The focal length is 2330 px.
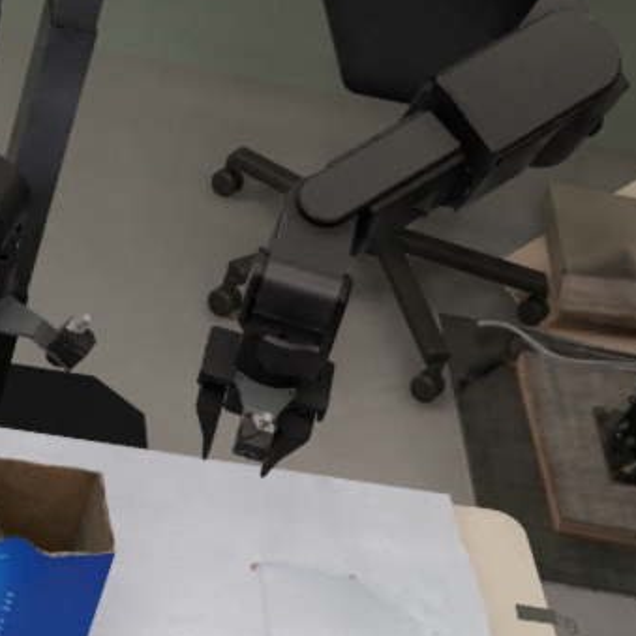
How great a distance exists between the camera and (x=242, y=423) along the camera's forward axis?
1718mm

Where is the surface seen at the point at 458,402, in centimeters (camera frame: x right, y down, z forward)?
(21.5, 12.9, 355.6)

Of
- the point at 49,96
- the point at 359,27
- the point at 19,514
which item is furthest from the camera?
the point at 359,27

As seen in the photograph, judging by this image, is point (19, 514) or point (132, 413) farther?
point (132, 413)

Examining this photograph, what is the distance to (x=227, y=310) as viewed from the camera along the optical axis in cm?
353.7

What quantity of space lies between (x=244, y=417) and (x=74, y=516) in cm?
26.2

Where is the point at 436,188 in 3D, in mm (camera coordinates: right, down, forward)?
(93, -101, 1824)

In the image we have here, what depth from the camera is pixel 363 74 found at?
10.750 feet

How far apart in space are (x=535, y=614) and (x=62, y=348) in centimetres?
67.8

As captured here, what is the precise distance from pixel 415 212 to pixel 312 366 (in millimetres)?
157

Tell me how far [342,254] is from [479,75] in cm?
19.3

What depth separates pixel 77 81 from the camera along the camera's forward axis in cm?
227.6

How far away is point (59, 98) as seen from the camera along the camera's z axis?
2285mm

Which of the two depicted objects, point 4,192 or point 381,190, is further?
point 381,190

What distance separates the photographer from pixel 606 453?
11.514 ft

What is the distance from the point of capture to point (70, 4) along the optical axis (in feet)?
7.304

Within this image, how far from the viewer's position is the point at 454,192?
185.5 centimetres

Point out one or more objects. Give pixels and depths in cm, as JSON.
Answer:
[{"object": "blue open cardboard box", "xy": [4, 569], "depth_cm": 181.3}]
